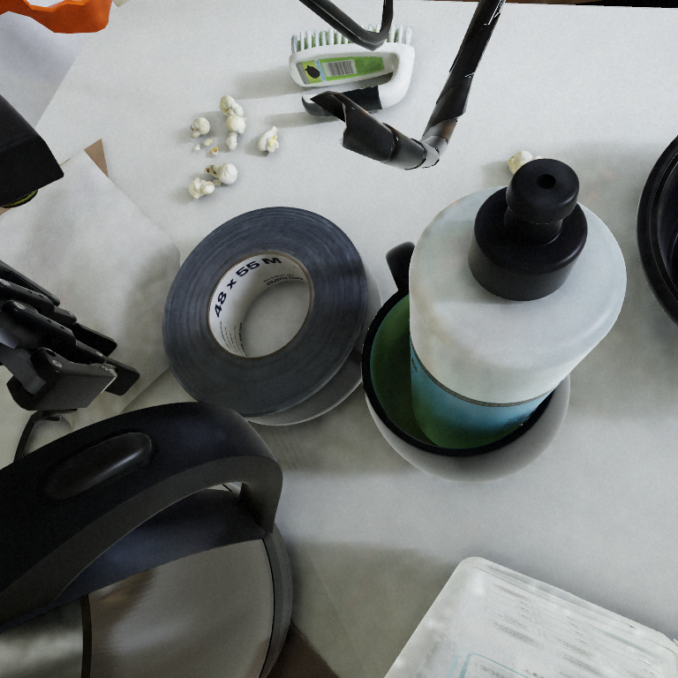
I'd like the distance from the camera to the white brush @ (333,64). Give it in centimeters.
Answer: 40.5 centimetres.
Quick sanity check: the gray tape @ (237,248) more than 20 centimetres out from the camera?
Answer: Yep.
Is the gap between the camera and pixel (545,325) smaller than 7 centimetres?
Answer: Nope.
What's the depth of pixel (578,553) in this frame? Give it in centimeters.
Answer: 27.3 centimetres.
